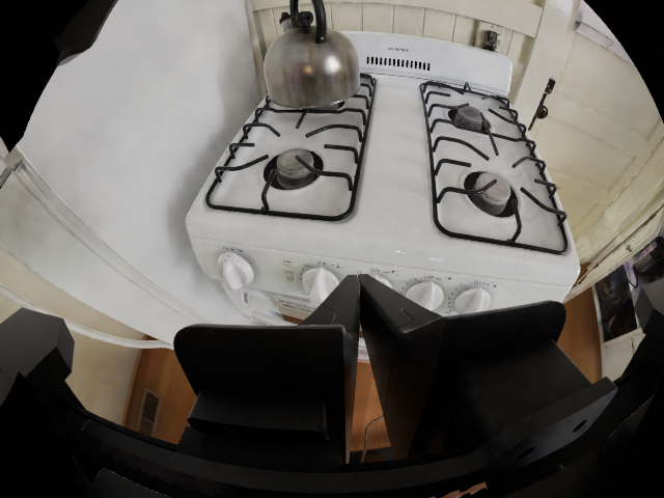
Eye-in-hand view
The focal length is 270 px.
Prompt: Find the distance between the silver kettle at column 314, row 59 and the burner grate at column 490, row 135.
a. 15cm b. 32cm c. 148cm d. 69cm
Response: b

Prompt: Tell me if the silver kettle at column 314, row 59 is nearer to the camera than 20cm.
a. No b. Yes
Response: a

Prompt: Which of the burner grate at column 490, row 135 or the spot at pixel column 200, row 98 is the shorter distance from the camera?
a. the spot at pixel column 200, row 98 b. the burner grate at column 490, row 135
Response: b

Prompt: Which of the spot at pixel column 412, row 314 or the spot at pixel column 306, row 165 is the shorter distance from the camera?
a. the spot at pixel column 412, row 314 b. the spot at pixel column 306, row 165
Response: a

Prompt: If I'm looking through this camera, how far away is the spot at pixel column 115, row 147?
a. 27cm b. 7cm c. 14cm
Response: a

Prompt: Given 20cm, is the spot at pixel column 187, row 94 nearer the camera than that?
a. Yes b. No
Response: b

